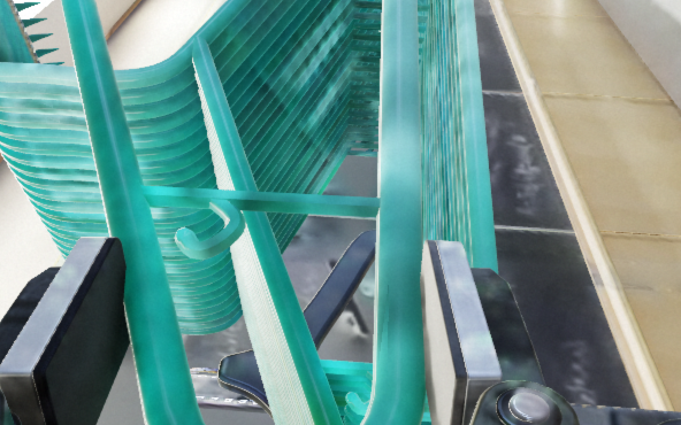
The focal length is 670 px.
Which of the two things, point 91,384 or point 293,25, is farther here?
point 293,25

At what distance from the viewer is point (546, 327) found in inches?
74.84

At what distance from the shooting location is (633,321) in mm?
1846

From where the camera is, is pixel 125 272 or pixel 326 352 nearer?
pixel 125 272

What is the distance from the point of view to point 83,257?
111mm

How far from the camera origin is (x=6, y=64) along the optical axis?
10.82 inches

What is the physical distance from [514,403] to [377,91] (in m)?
0.441

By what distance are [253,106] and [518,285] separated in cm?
179.9

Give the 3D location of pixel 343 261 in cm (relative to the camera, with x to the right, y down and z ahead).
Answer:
(0.3, 5.1, 70.3)

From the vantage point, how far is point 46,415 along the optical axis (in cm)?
9.2

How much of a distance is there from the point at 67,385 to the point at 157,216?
261 mm

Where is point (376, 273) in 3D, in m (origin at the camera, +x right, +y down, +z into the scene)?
(0.007, 0.012, 0.127)

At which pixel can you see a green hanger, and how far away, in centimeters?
(162, 396), 10.9 centimeters

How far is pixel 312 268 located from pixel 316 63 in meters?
1.662

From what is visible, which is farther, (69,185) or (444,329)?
(69,185)

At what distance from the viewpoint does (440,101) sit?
13.76 inches

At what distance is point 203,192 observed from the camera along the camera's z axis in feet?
0.444

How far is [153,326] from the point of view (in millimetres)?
116
